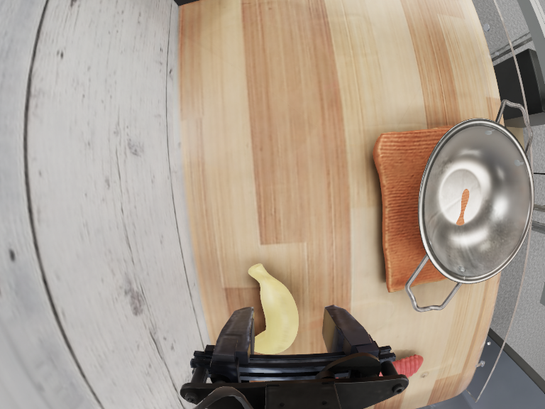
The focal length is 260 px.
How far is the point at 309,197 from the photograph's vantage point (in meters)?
0.16

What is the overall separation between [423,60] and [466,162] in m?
0.08

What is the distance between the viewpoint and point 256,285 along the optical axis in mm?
175

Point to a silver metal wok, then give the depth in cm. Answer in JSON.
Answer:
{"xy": [497, 162], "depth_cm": 12.7}

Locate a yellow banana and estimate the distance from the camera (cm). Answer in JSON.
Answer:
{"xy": [269, 344], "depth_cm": 15.8}

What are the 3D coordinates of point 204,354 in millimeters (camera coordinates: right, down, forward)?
(-33, 74, 110)

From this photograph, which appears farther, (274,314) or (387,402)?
(387,402)

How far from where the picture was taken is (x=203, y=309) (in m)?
0.18

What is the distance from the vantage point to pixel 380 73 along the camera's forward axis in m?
0.15

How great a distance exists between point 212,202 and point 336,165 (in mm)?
84

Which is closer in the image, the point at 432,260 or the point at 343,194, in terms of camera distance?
the point at 432,260

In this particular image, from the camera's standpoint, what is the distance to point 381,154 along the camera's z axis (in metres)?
0.14

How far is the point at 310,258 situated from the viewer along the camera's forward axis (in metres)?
0.17

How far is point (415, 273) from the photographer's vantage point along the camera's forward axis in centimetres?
12.4

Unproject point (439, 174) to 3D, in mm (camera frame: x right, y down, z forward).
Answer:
(105, -19, 140)

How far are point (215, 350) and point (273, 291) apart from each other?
6.0 cm

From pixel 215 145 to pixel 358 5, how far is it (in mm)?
147

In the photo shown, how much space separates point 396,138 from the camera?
138mm

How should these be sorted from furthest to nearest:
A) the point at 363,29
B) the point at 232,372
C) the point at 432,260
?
the point at 363,29, the point at 432,260, the point at 232,372
